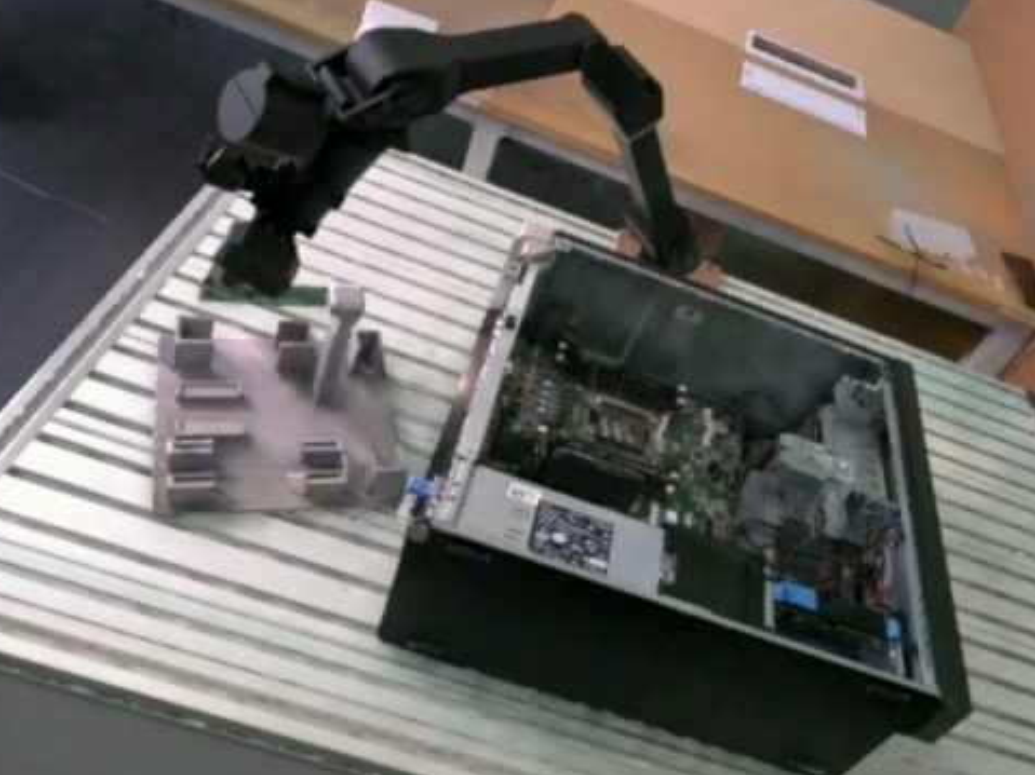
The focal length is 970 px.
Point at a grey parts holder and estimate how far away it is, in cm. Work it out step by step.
Location: (266, 424)
Endpoints: (155, 405), (390, 393)
Size in the image = sqrt((390 - 155)^2 + (405 - 393)^2) = 235 px
Physical size ≈ 21.9 cm
Distance from the camera = focal length * physical size / size in the image = 970 * 21.9 / 235 = 90.4 cm
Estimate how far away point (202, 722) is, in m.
0.747
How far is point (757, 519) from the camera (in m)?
1.044
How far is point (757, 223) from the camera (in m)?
1.735
